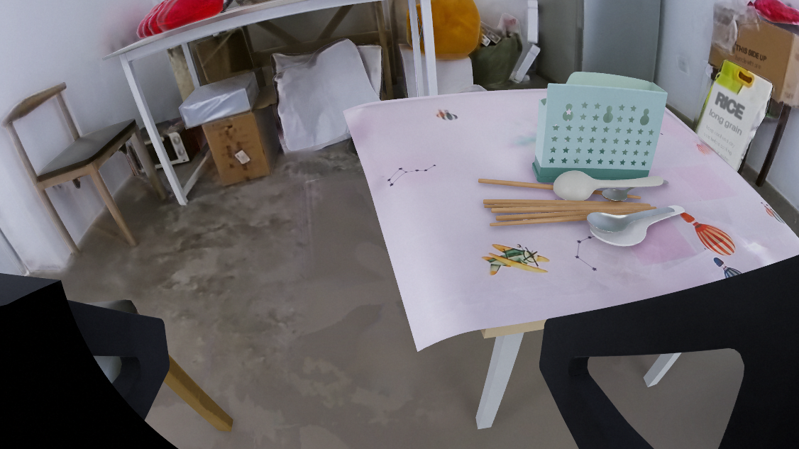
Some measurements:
1. In the wrist view, how should the gripper be shifted to sit in line with pixel (580,216), in centimeters? No need to be exact.
28 to the right, 2 up
2. How far apart sideways are the gripper tips and pixel (574,213), and in what direction, in centimeters? No need to be exact.
28 to the right
3. Advance the TCP 20 centimetres along its approach direction: would it remain short of pixel (580,216)?
yes
4. What's the along-axis gap between the gripper tips and pixel (574,213), in centimeters? No need to be exact. Leave out the unit.
34
